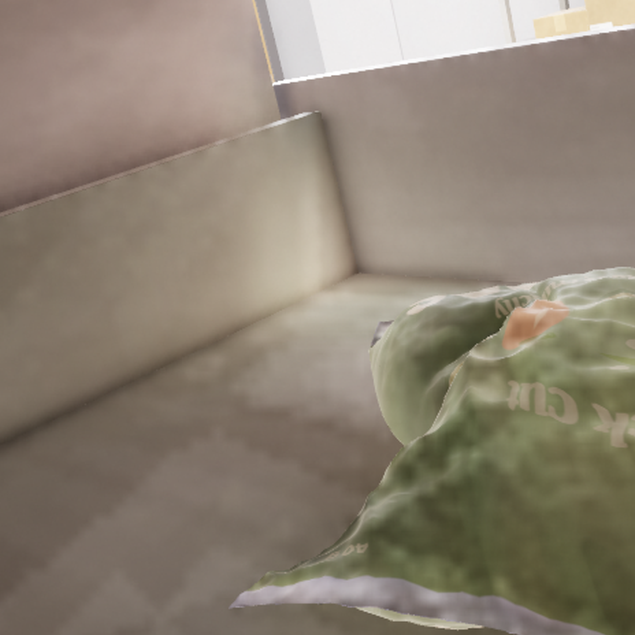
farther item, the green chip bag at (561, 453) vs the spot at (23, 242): spot at (23, 242)
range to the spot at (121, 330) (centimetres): 52
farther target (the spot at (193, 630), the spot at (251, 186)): spot at (251, 186)
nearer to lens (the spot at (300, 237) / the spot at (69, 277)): spot at (69, 277)
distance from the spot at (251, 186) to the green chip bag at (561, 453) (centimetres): 37
